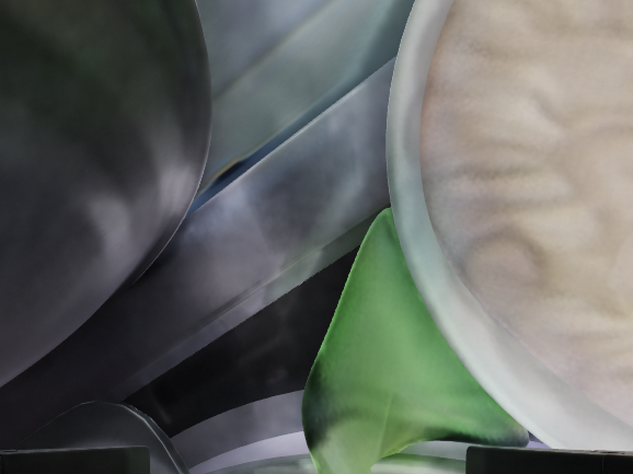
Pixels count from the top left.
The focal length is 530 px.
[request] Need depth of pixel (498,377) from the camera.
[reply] ~18.3 centimeters
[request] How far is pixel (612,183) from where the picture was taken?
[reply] ~17.0 centimeters
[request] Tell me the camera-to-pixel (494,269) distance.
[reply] ~18.5 centimeters
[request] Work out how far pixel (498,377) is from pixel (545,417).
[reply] ~2.0 centimeters
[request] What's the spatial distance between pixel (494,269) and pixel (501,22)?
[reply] ~8.4 centimeters
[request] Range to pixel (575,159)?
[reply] ~17.4 centimeters
